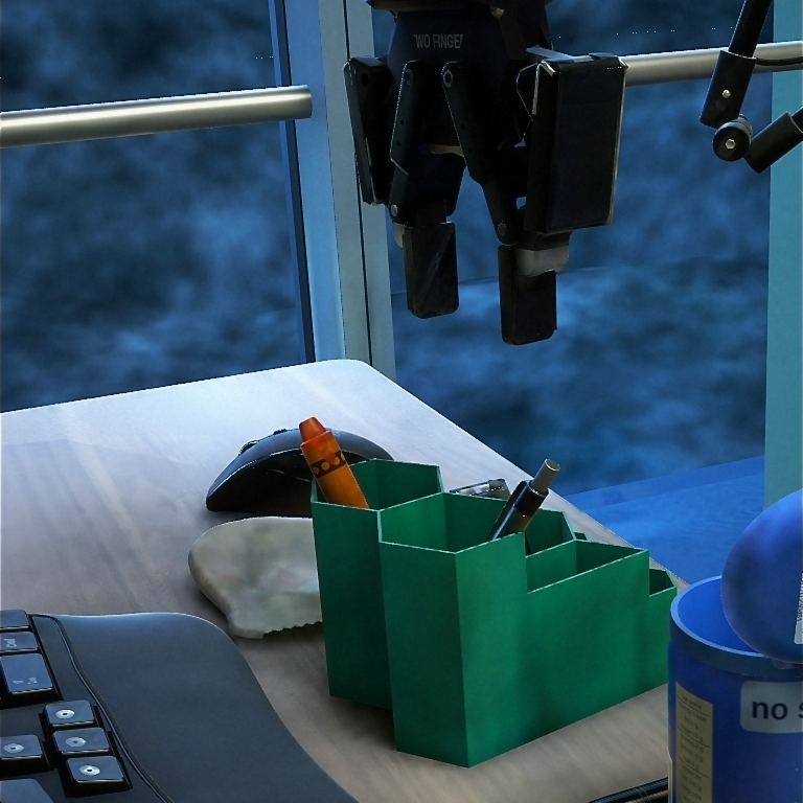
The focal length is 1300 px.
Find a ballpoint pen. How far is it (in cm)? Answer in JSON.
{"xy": [509, 519], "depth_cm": 46.3}
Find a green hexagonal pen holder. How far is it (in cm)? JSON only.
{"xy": [579, 618], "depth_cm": 48.9}
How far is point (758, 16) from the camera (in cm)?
80.2
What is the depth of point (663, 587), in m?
0.532
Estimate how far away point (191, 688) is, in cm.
49.5
